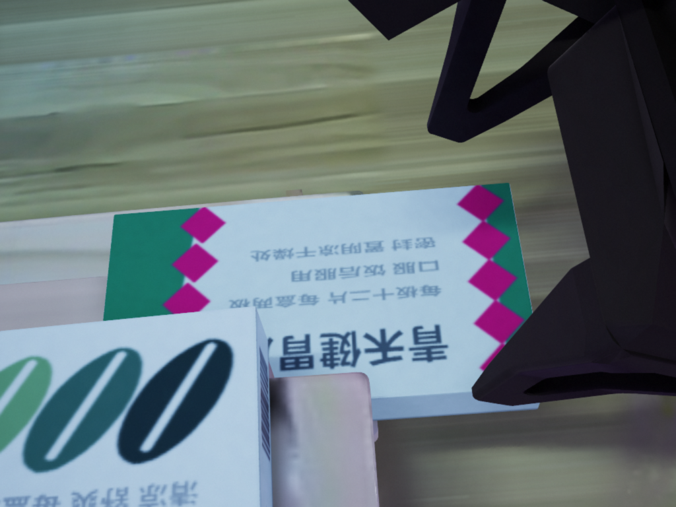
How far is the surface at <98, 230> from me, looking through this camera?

15.4 inches

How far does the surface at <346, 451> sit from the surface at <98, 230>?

8.7 inches

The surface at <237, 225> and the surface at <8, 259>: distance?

5.8 inches

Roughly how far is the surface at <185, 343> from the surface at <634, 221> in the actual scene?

4.1 inches

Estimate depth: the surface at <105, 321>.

8.2 inches

